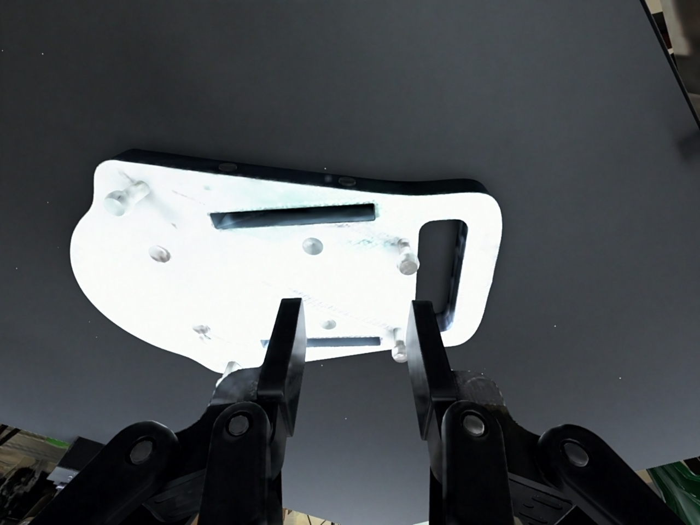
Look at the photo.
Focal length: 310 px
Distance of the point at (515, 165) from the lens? From the viewpoint of this photo, the point at (515, 165) is 17.5 centimeters away.
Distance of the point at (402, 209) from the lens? From the viewpoint of this photo, the point at (402, 209) is 17.1 centimeters away.
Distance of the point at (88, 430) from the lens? From the viewpoint of this photo, the point at (88, 430) is 39.9 centimeters away.
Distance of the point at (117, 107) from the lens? From the viewpoint of this photo, the point at (117, 107) is 16.4 centimeters away.
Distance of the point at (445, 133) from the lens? From the viewpoint of this photo, the point at (445, 133) is 16.6 centimeters away.
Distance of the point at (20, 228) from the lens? From the viewpoint of this photo, the point at (20, 228) is 21.4 centimeters away.
